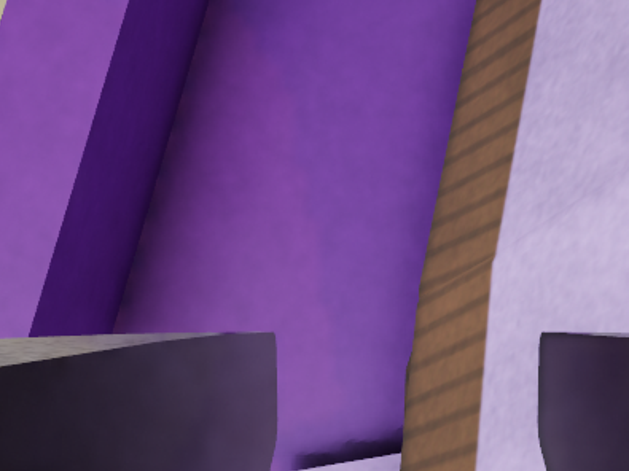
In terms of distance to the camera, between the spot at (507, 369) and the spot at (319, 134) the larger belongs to the spot at (319, 134).
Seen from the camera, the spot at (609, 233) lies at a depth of 22.4 cm.
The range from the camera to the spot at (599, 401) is 10.2 cm.
